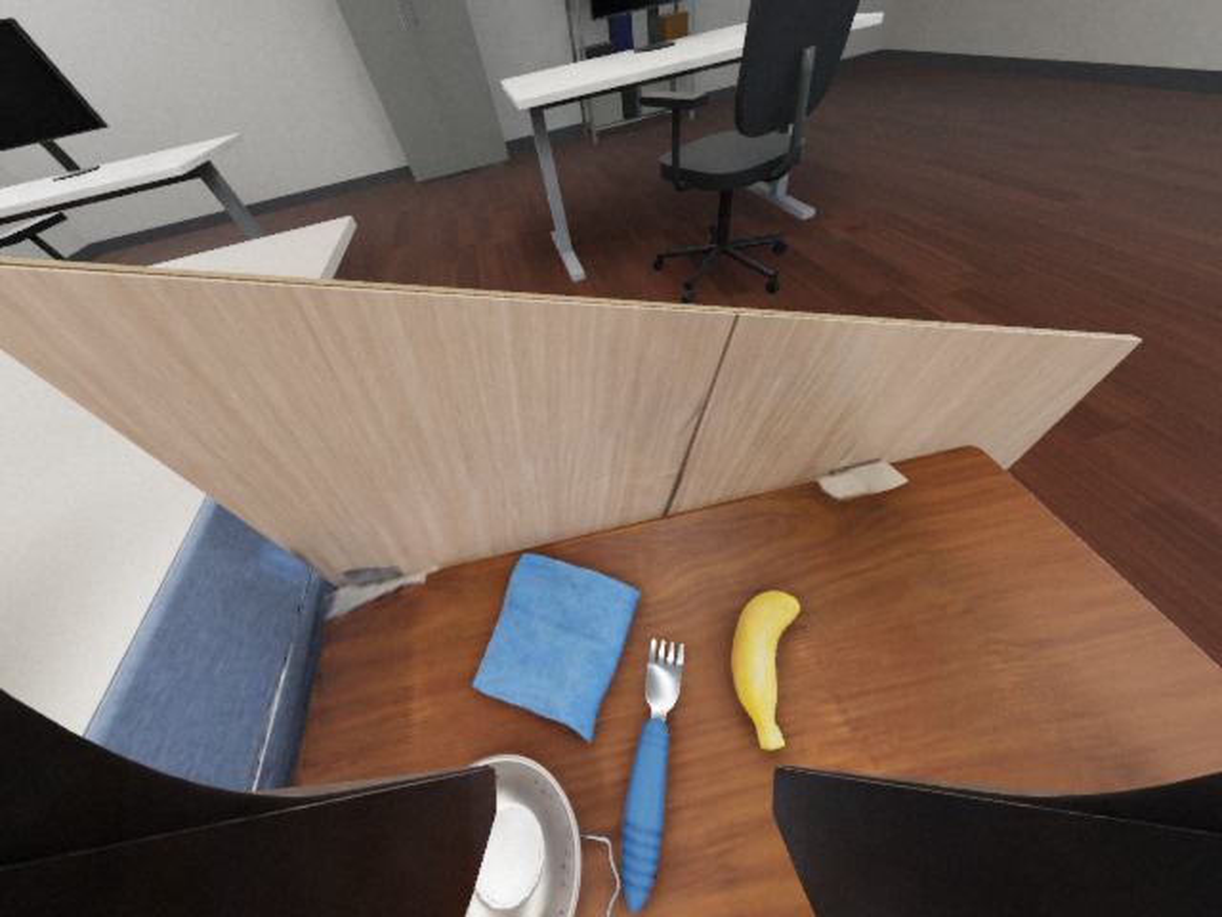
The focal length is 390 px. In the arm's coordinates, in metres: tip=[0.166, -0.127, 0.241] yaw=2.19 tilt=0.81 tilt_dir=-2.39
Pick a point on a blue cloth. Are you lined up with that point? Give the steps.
Blue cloth: at (552, 663)
Spot straight below the gripper: (665, 781)
Error right in the picture: about -0.080 m
Error up in the picture: about 0.070 m
Picture right, in the arm's axes = (cos(yaw), sin(yaw)) = (cos(2.19), sin(2.19)) = (-0.580, 0.814)
Picture up, in the arm's axes = (-sin(yaw), cos(yaw)) = (-0.814, -0.580)
Move = error right * picture right + error up * picture up = -0.080 * (-0.580, 0.814) + 0.070 * (-0.814, -0.580) = (-0.011, -0.106) m
Goal = tip + move = (0.166, -0.127) + (-0.011, -0.106) = (0.155, -0.233) m
Length of the move = sqrt((-0.011)^2 + (-0.106)^2) = 0.107 m
Lined up (within 0.02 m)? 0.107 >= 0.02, so no
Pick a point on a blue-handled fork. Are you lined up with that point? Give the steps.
Blue-handled fork: at (636, 866)
Spot straight below the gripper: (665, 781)
Error right in the picture: about -0.020 m
Error up in the picture: about -0.036 m
Picture right, in the arm's axes = (cos(yaw), sin(yaw)) = (cos(2.19), sin(2.19)) = (-0.580, 0.814)
Picture up, in the arm's axes = (-sin(yaw), cos(yaw)) = (-0.814, -0.580)
Move = error right * picture right + error up * picture up = -0.020 * (-0.580, 0.814) + (-0.036) * (-0.814, -0.580) = (0.041, 0.005) m
Goal = tip + move = (0.166, -0.127) + (0.041, 0.005) = (0.207, -0.122) m
Length of the move = sqrt(0.041^2 + 0.005^2) = 0.041 m
Lined up (within 0.02 m)? 0.041 >= 0.02, so no
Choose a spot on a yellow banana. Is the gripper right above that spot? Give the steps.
Yellow banana: at (764, 635)
Spot straight below the gripper: (665, 781)
Error right in the picture: about 0.077 m
Error up in the picture: about 0.079 m
Picture right, in the arm's axes = (cos(yaw), sin(yaw)) = (cos(2.19), sin(2.19)) = (-0.580, 0.814)
Picture up, in the arm's axes = (-sin(yaw), cos(yaw)) = (-0.814, -0.580)
Move = error right * picture right + error up * picture up = 0.077 * (-0.580, 0.814) + 0.079 * (-0.814, -0.580) = (-0.109, 0.017) m
Goal = tip + move = (0.166, -0.127) + (-0.109, 0.017) = (0.057, -0.110) m
Length of the move = sqrt((-0.109)^2 + 0.017^2) = 0.110 m
Lined up (within 0.02 m)? 0.110 >= 0.02, so no
